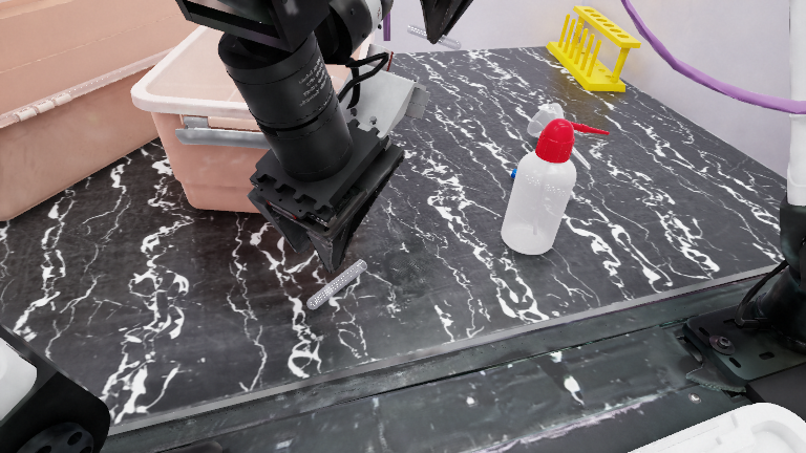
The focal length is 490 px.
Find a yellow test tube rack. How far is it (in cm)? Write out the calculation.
Pixel: (569, 56)
Edges: (576, 79), (616, 25)
Size in the image = √((616 - 576)² + (79 - 25)²) = 67 px
Physical size ≈ 12.5 cm
Distance = focal length × physical size / size in the image = 490 × 12.5 / 67 = 91.4 cm
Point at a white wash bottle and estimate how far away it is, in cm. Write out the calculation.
Pixel: (537, 200)
Edges: (510, 197), (564, 211)
Size in the image = √((564 - 510)² + (211 - 197)²) = 56 px
Physical size ≈ 5.8 cm
Distance = focal length × physical size / size in the image = 490 × 5.8 / 56 = 50.8 cm
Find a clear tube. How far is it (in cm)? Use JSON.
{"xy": [327, 292], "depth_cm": 46.0}
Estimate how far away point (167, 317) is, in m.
0.437
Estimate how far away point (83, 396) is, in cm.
22.7
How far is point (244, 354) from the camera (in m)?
0.413
